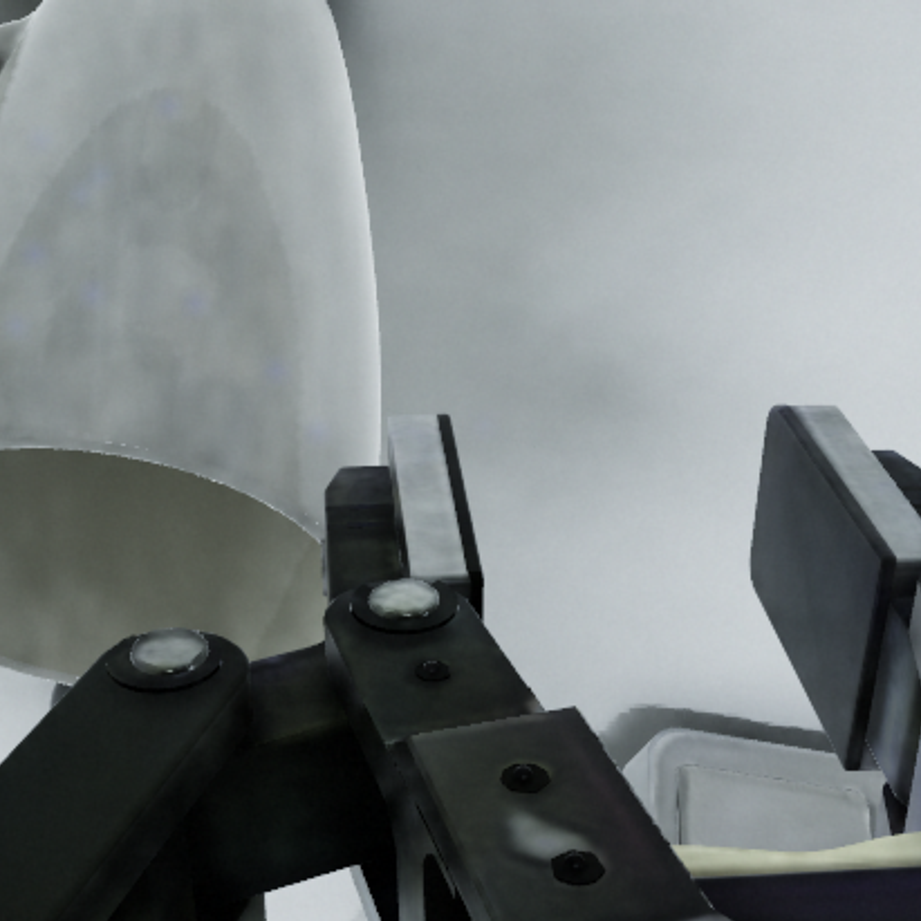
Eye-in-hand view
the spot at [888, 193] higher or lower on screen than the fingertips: higher
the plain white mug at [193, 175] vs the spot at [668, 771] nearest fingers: the plain white mug
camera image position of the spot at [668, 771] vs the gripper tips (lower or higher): lower
